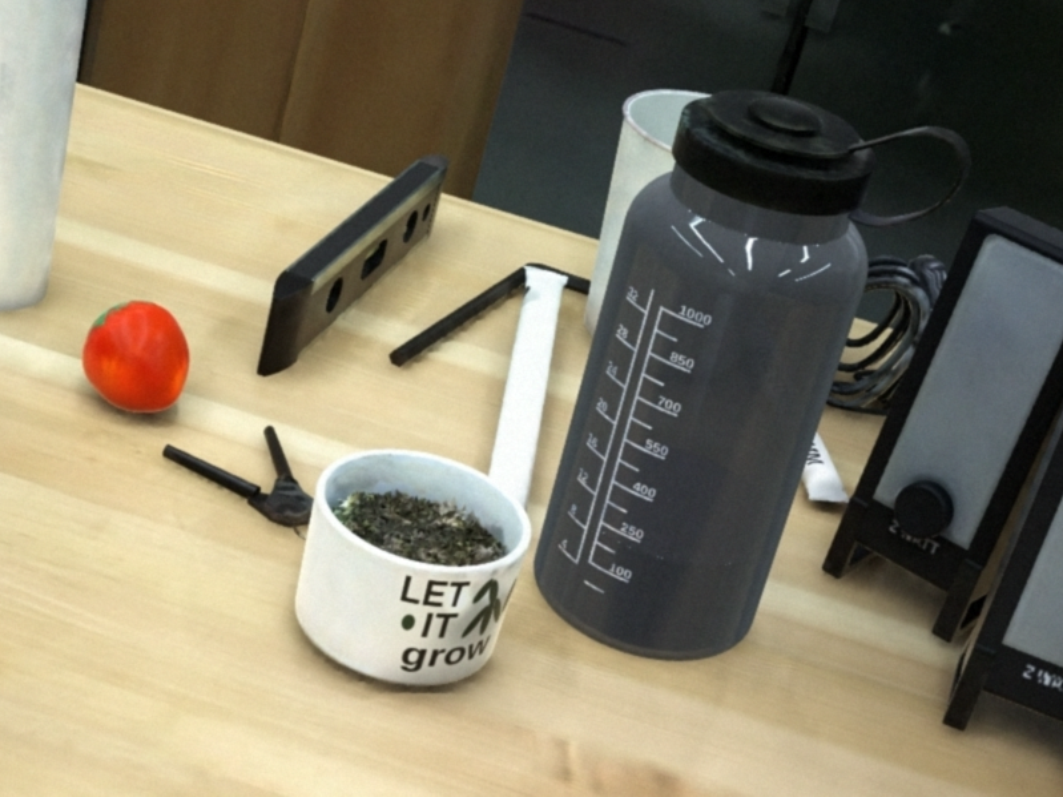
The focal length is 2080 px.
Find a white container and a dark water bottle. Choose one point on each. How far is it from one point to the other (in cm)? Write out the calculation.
White container: at (422, 536), depth ≈ 77.4 cm
Dark water bottle: at (777, 298), depth ≈ 73.0 cm
Gap across the image ≈ 15.1 cm
Depth gap = 77.4 - 73.0 = 4.4 cm
Straight-line distance = sqrt(gap across the image^2 + depth gap^2) = sqrt(15.1^2 + 4.4^2) = 15.7 cm
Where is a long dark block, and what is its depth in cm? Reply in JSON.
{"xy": [387, 233], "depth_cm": 103.4}
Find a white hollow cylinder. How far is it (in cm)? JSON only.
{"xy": [1, 52], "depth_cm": 88.2}
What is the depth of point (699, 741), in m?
0.767
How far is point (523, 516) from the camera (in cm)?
76.9
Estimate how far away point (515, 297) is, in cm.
107.4
